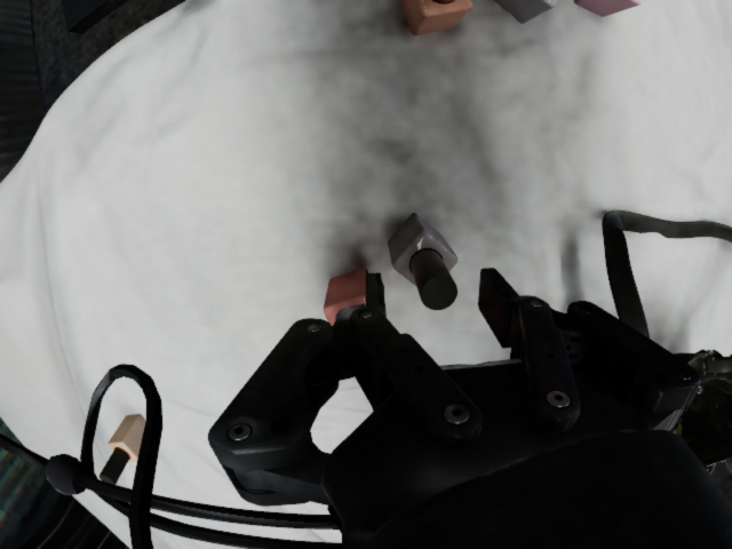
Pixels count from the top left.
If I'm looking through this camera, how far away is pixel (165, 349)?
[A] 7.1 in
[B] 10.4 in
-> B
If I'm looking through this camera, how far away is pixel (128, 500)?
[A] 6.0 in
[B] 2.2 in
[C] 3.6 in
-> C
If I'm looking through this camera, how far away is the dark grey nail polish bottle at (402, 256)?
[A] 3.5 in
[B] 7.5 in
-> B
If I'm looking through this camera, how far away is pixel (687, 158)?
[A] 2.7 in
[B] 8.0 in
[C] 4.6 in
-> B
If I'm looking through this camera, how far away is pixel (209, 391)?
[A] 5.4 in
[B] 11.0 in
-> B
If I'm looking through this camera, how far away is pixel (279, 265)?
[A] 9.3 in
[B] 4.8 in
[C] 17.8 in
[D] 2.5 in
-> A
